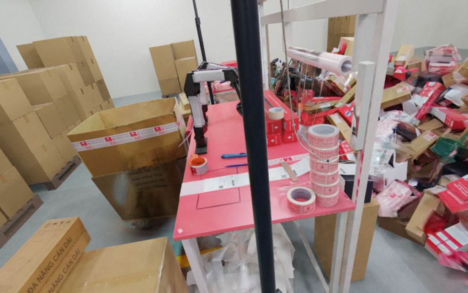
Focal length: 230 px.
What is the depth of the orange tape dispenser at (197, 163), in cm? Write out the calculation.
Real span ≈ 9.7 cm
Opposite edges: (189, 165), (207, 161)
Span in pixels = √((207 - 189)² + (165 - 161)²) = 18 px
Distance from the camera = focal length × real span / span in pixels = 230 × 9.7 / 18 = 123.9 cm
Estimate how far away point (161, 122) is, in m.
1.70
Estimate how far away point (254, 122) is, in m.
0.35
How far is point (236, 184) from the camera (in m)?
1.07
